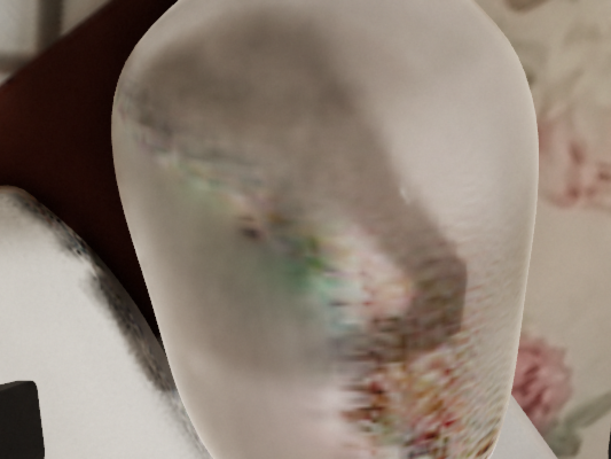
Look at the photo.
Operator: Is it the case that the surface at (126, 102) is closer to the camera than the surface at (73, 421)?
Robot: Yes
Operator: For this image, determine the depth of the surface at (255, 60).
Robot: Roughly 13.4 cm from the viewpoint.
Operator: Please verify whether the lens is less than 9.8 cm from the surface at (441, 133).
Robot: No
